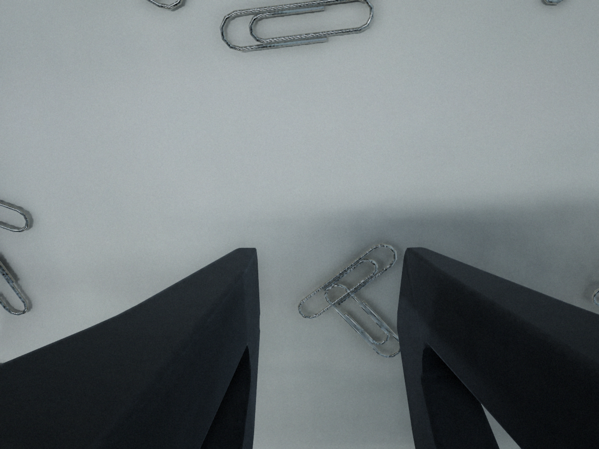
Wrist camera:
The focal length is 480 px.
The scene depth at the spot at (516, 317) is 0.036 meters.
The distance between the camera and the paper clip @ (285, 7) comes out to 0.087 meters.
The estimated distance from the paper clip @ (285, 7) to the spot at (109, 327) is 0.072 meters.
